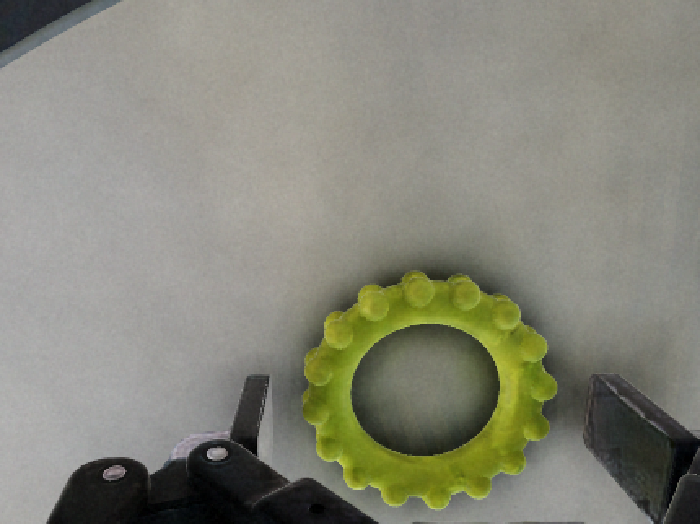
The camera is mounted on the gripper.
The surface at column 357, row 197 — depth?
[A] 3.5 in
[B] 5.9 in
B

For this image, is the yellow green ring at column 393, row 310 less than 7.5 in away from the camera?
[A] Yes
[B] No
A

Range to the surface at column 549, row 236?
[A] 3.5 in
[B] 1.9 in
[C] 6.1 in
C

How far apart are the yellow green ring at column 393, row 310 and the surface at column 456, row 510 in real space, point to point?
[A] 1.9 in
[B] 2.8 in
B

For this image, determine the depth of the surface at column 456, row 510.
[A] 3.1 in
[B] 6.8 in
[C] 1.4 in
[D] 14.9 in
B

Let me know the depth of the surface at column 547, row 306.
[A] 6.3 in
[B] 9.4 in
A

